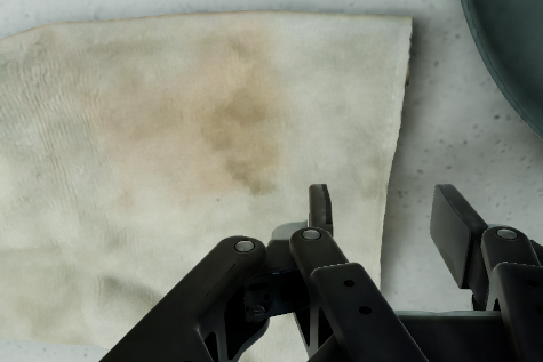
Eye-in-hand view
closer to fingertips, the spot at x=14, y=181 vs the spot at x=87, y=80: the spot at x=87, y=80
